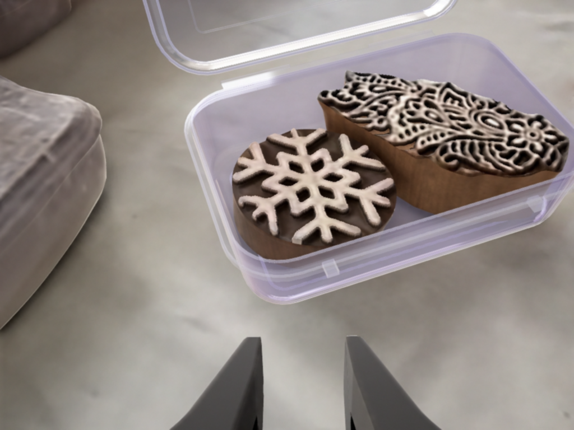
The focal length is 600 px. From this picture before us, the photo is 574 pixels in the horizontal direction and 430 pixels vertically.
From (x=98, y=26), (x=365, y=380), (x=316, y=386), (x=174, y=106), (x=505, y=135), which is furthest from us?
(x=98, y=26)

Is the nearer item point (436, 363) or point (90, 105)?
point (436, 363)

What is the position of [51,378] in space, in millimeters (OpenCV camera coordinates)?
(-81, 56, 205)

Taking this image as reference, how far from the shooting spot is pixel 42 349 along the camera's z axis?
0.693ft

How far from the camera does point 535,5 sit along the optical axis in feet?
1.077

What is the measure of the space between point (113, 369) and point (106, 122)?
0.128 m

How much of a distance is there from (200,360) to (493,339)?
0.101m

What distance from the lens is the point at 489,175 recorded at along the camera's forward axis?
211 millimetres

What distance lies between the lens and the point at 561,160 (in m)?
0.213

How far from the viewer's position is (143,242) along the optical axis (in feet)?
0.781

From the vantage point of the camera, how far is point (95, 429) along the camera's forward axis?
0.192 m

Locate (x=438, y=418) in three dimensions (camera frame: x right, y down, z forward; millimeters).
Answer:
(48, 65, 190)

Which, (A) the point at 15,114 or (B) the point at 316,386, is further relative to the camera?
(A) the point at 15,114

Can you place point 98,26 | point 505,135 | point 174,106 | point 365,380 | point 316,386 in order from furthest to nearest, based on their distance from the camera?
point 98,26 → point 174,106 → point 505,135 → point 316,386 → point 365,380

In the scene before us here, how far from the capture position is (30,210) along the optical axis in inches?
8.12

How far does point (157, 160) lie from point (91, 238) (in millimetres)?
48

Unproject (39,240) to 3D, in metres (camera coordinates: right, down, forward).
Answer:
(-0.090, 0.009, 0.216)

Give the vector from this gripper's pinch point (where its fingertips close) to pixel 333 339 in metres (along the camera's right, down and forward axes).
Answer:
(0.013, 0.015, 0.092)

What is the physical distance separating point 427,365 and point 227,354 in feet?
0.224

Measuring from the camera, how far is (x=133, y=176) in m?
0.261

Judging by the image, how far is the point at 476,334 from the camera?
8.16 inches

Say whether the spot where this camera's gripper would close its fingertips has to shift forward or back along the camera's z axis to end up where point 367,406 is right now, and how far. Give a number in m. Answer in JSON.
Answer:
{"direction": "back", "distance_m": 0.034}

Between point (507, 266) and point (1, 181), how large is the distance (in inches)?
7.26

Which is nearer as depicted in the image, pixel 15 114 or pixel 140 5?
pixel 15 114

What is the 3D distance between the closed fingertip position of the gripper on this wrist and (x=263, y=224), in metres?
0.095

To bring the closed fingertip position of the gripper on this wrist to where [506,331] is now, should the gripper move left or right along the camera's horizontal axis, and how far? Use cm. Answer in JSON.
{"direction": "right", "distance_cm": 7.3}

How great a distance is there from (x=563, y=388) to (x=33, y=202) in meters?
0.188
